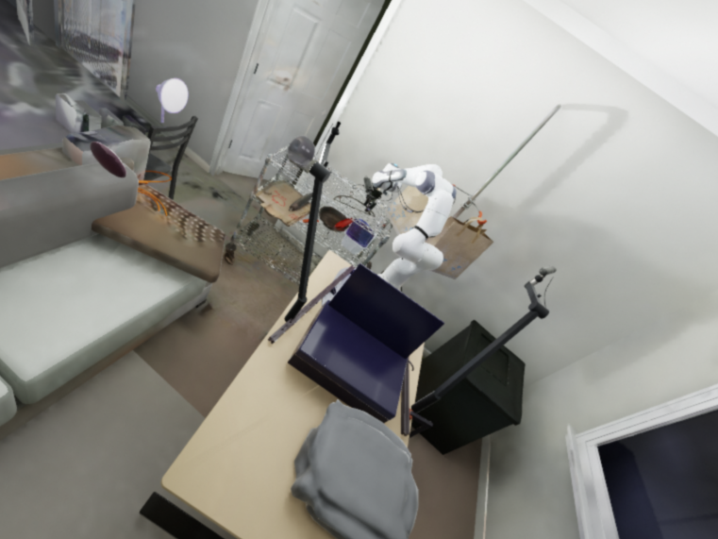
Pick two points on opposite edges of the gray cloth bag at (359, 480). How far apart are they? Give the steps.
True size: about 40.6 cm
Edges: (299, 450), (417, 509)
Apparent size = sqrt((417 - 299)^2 + (509 - 450)^2) = 132 px
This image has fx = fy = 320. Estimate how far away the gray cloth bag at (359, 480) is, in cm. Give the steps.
Depth = focal length * true size / apparent size = 320 * 40.6 / 132 = 98.4 cm
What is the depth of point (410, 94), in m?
2.13
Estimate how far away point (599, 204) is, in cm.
192.8
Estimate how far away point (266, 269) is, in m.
2.70
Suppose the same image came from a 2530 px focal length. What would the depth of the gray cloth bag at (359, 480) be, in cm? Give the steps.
Depth = focal length * true size / apparent size = 2530 * 40.6 / 132 = 778.2 cm
